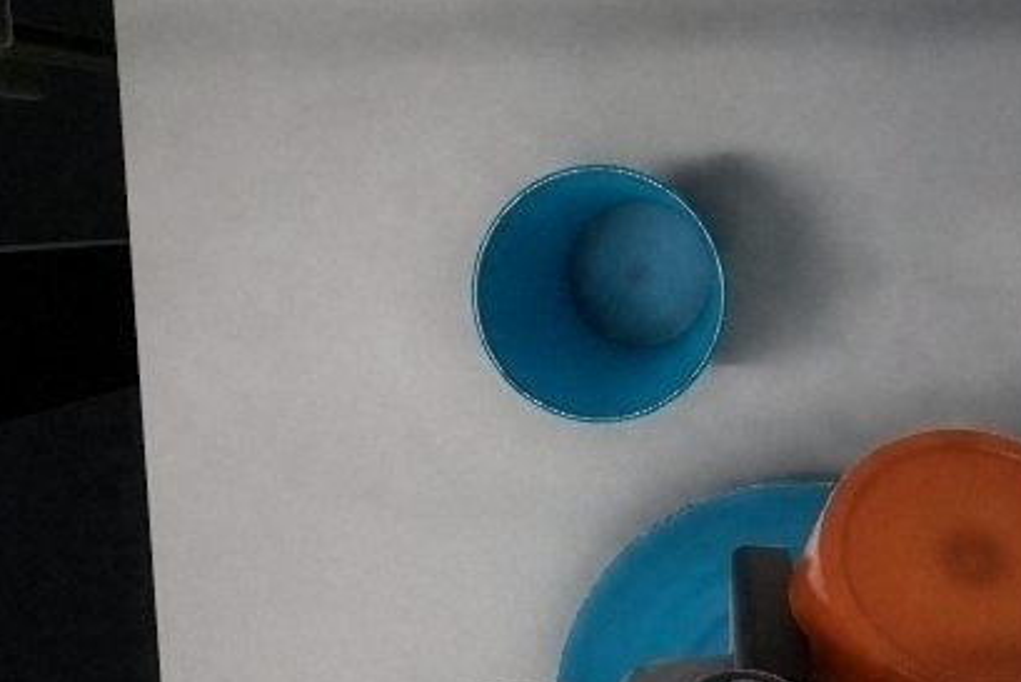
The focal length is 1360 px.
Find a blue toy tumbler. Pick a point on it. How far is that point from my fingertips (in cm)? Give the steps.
Where the fingertips would meet: pixel (911, 623), depth ≈ 16.8 cm
Blue toy tumbler: pixel (547, 296), depth ≈ 25.5 cm
Ahead = object depth - fingertip depth = 25.5 - 16.8 = 8.7 cm
Right of the fingertips ≈ -4.7 cm
Down from the fingertips ≈ -4.7 cm
Distance = √(ahead² + right² + down²) = √(8.7² + (-4.7)² + (-4.7)²) = 10.9 cm
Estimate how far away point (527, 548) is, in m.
0.28
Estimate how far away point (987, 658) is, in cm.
12.9
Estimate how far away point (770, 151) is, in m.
0.26
